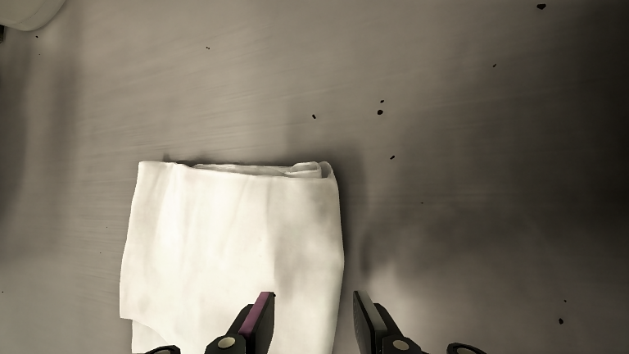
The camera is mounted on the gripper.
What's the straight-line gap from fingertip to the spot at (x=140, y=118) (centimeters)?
Approx. 24.8cm.
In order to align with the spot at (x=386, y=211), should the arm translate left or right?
Right.
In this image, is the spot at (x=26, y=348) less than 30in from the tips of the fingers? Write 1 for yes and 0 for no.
1
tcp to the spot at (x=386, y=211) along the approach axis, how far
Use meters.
Approx. 0.015m.
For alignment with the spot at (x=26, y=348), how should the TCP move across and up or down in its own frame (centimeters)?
35.8cm left and 13.0cm down.
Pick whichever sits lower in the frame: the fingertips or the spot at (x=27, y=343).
The spot at (x=27, y=343).
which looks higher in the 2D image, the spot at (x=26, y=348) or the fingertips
The fingertips.
